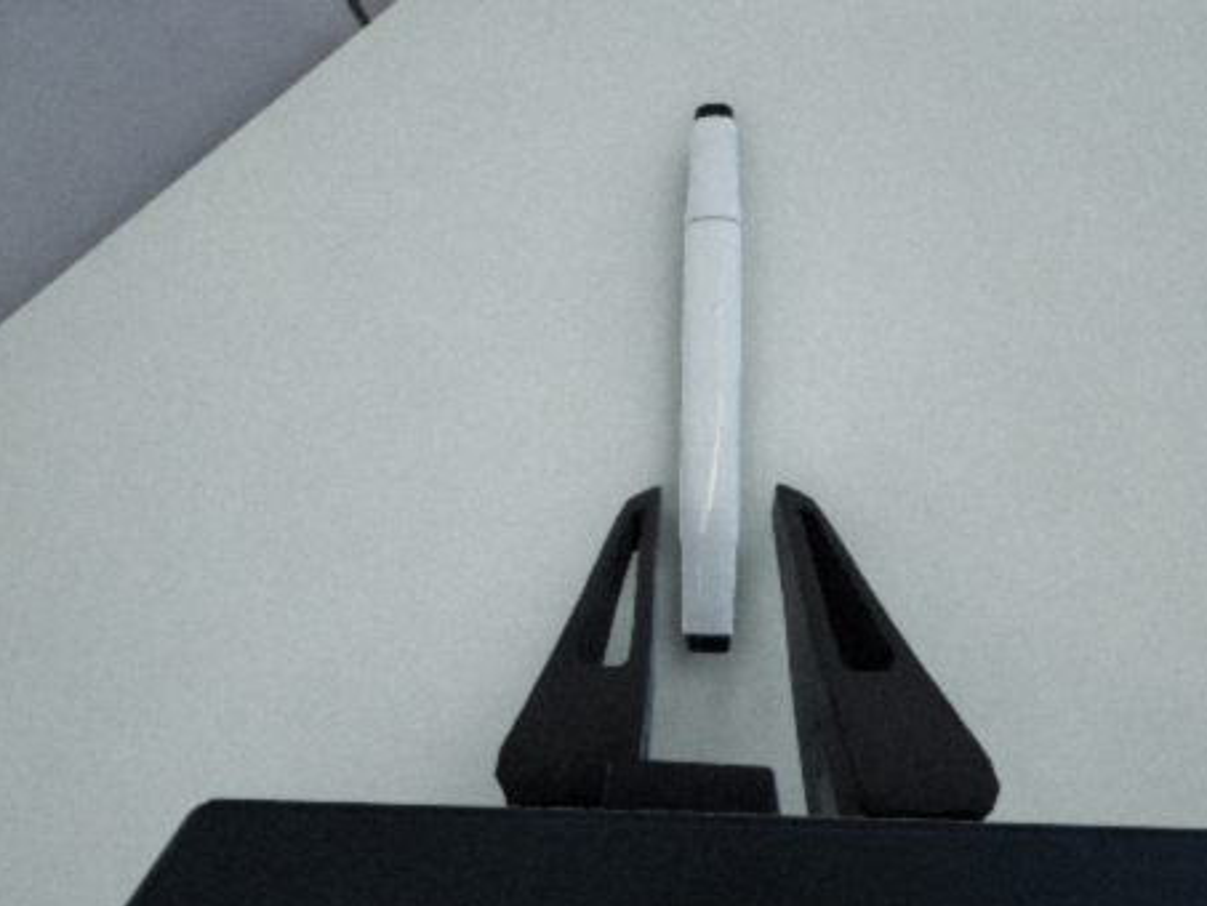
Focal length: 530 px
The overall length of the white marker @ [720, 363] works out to 8 cm.
